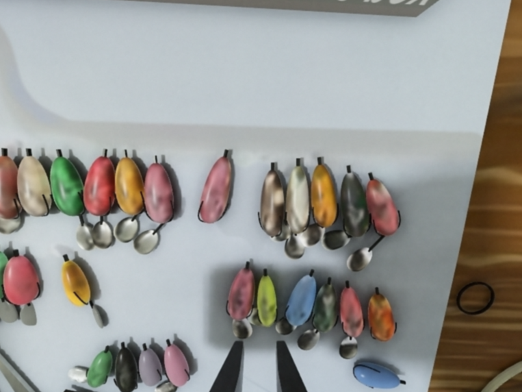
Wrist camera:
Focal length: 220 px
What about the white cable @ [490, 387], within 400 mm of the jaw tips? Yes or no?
Yes.

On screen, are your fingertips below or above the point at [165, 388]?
Above.

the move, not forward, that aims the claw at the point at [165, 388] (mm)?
left: 68 / down: 78

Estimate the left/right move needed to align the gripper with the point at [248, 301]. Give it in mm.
left: 8

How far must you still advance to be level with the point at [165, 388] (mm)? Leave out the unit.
24

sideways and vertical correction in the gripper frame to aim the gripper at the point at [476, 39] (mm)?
right: 113 / up: 139

